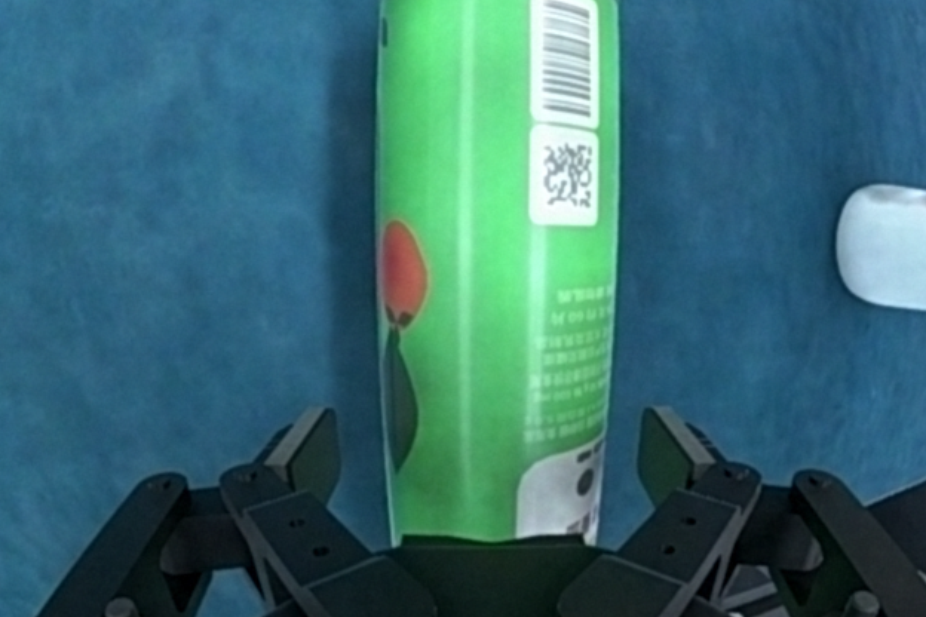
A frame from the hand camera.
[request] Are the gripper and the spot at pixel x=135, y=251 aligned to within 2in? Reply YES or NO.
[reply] NO
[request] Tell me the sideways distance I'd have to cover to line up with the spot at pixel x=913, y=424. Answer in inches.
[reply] Around 11in right.
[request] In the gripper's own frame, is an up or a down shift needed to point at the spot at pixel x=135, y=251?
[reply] It's up in the gripper's frame.
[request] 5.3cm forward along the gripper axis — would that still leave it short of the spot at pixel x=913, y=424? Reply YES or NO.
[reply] YES
